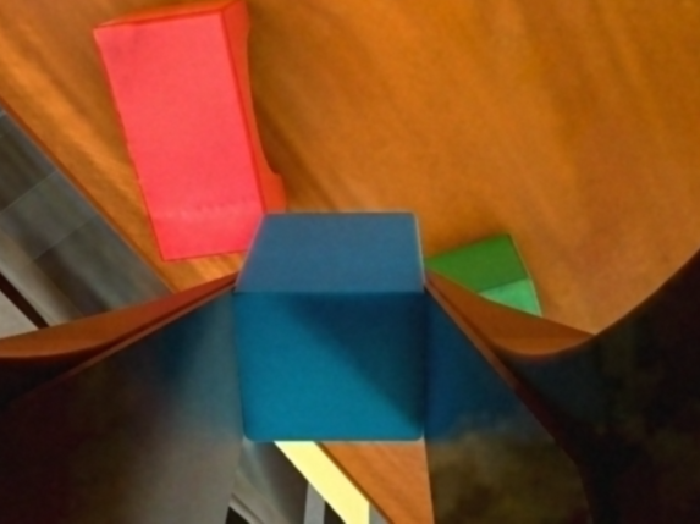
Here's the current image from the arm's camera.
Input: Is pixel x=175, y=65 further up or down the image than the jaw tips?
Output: Up
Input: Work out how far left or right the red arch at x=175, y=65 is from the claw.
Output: Left: 3.9 centimetres
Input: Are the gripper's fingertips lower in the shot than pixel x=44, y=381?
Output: No
